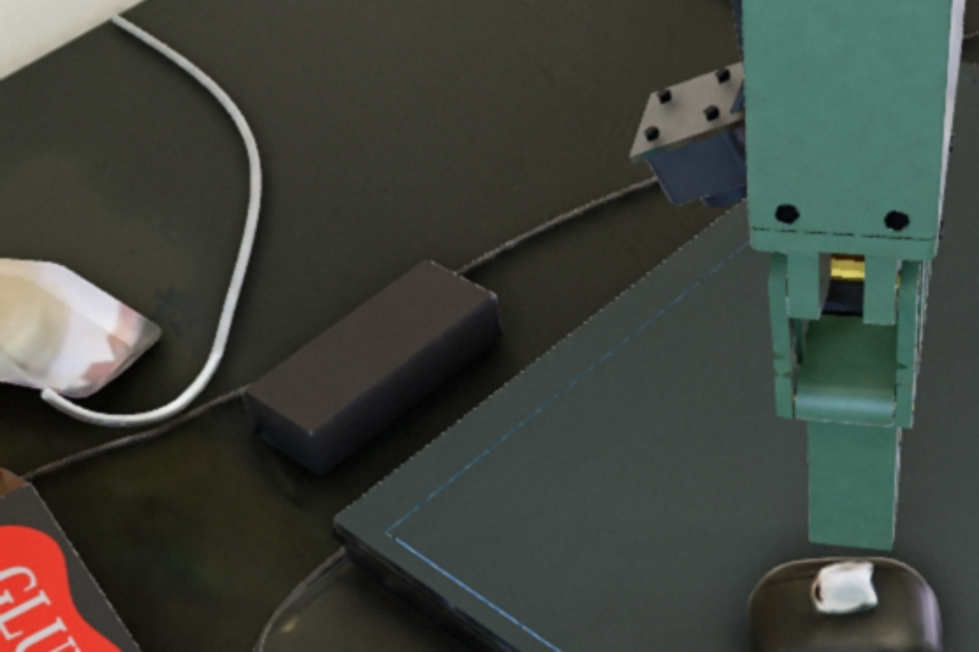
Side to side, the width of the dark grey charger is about 0.05 meters.
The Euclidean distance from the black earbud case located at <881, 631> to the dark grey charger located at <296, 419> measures 0.26 meters.
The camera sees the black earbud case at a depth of 0.51 meters.
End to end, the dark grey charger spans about 0.11 meters.
